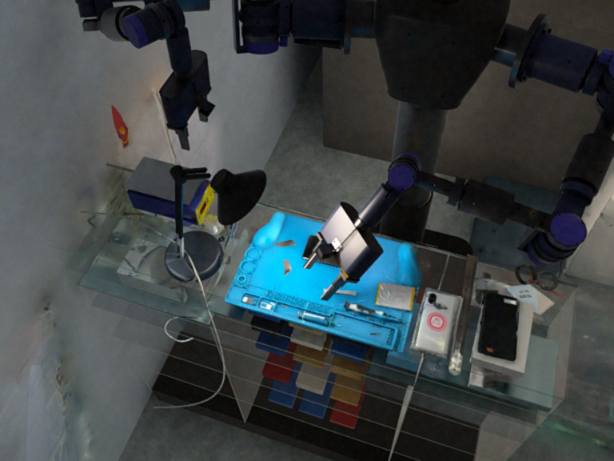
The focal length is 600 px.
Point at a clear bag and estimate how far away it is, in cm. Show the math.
Pixel: (444, 357)
Edge pixels: (417, 318), (453, 327)
Apparent size = sqrt((453 - 417)**2 + (327 - 318)**2) = 37 px
True size ~ 8.6 cm
Depth = focal length * true size / apparent size = 600 * 8.6 / 37 = 139.5 cm
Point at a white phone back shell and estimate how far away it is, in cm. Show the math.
Pixel: (437, 339)
Edge pixels: (421, 319), (451, 326)
Apparent size = sqrt((451 - 421)**2 + (326 - 319)**2) = 31 px
True size ~ 7.1 cm
Depth = focal length * true size / apparent size = 600 * 7.1 / 31 = 137.4 cm
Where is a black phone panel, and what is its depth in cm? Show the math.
Pixel: (495, 332)
Edge pixels: (483, 325), (518, 327)
Apparent size = sqrt((518 - 483)**2 + (327 - 325)**2) = 35 px
True size ~ 7.7 cm
Depth = focal length * true size / apparent size = 600 * 7.7 / 35 = 132.0 cm
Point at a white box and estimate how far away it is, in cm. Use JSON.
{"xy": [526, 320], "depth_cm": 137.3}
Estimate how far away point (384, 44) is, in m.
1.417
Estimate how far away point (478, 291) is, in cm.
145.6
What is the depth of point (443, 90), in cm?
146.5
